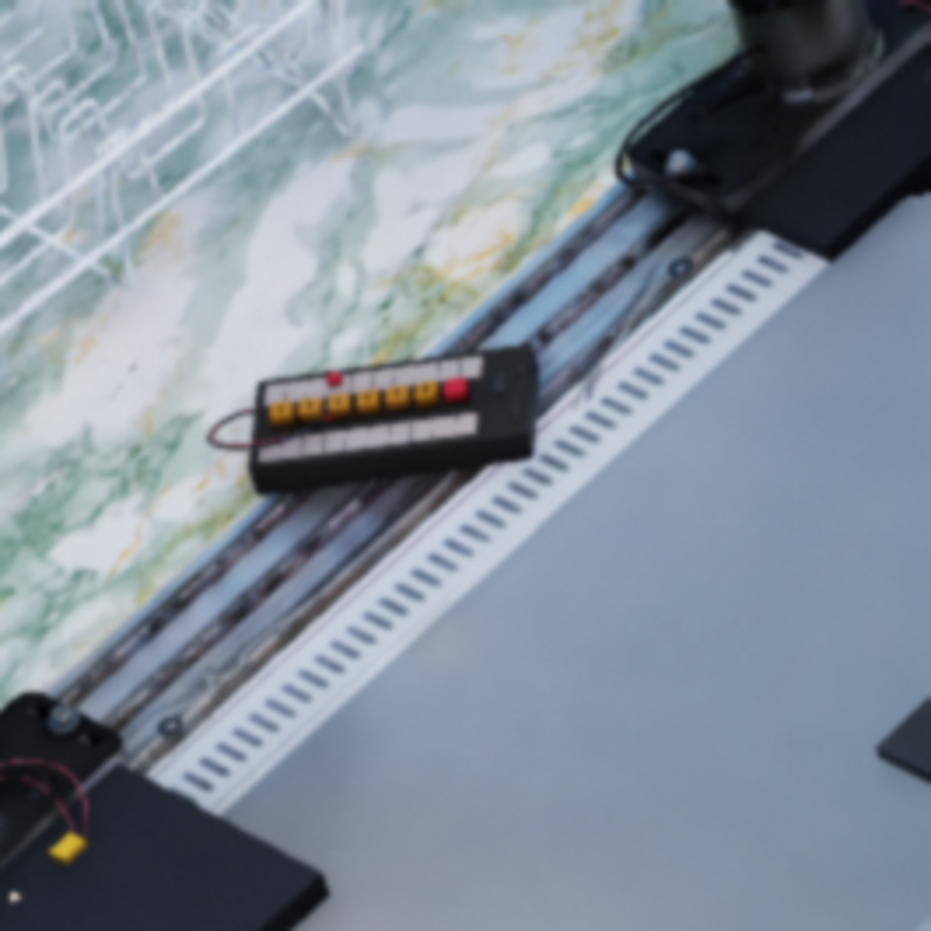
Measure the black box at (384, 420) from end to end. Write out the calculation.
True size ≈ 15.6 cm
Opposite edges: (212, 444), (538, 400)
Apparent size = √((538 - 212)² + (444 - 400)²) = 329 px
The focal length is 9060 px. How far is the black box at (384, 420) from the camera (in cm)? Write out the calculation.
Depth = focal length × true size / apparent size = 9060 × 15.6 / 329 = 429.6 cm
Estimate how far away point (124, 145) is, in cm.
430.0
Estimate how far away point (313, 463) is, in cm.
425.3
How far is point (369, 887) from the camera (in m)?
4.066
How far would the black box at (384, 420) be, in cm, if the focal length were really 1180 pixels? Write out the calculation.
Depth = focal length × true size / apparent size = 1180 × 15.6 / 329 = 56.0 cm
